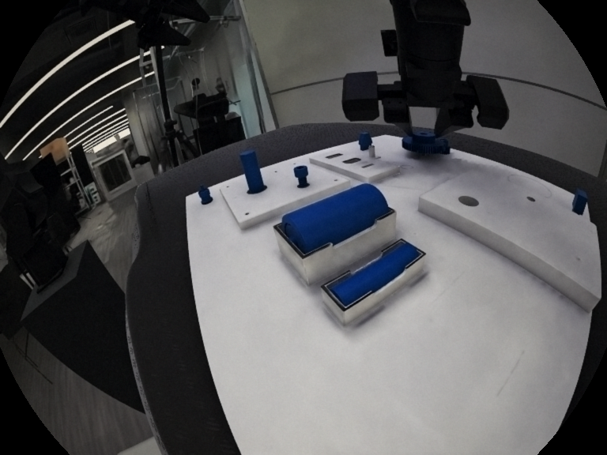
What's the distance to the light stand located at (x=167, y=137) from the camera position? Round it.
0.65 metres, roughly.

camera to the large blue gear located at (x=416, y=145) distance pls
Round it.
It's roughly 0.25 metres from the lens.

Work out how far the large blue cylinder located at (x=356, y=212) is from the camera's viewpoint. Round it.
Somewhere near 0.12 metres.

